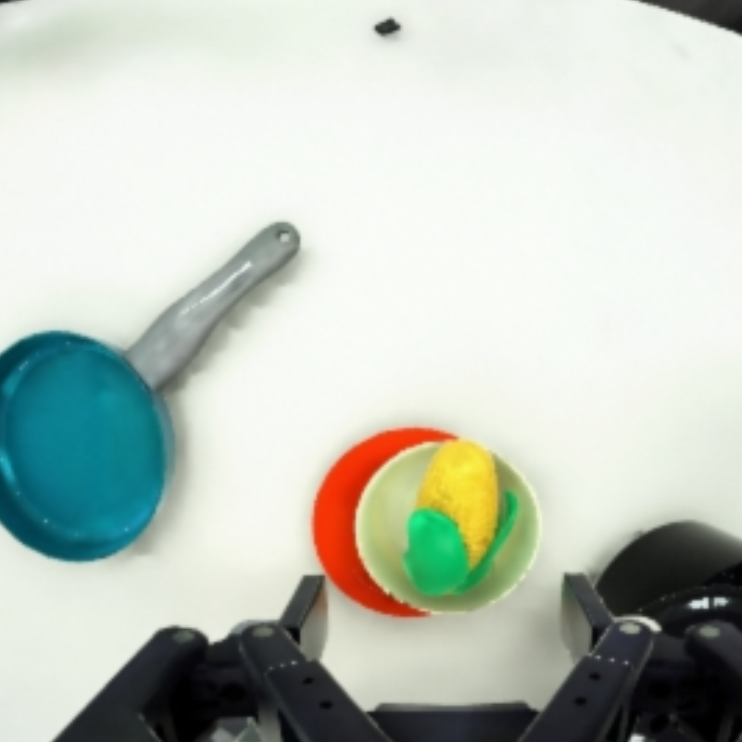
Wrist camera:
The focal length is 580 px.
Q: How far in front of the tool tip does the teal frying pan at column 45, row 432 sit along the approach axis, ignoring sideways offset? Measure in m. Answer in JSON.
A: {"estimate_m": 0.083}
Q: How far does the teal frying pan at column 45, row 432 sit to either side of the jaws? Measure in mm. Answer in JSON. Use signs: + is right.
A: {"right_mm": -205}
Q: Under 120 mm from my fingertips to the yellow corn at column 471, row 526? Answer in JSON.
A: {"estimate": true}
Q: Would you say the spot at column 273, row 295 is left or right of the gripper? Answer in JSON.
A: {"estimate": "left"}
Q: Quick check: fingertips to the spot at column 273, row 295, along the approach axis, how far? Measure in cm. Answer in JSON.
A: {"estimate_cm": 10.2}
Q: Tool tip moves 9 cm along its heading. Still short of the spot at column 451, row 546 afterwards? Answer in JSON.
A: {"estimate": false}
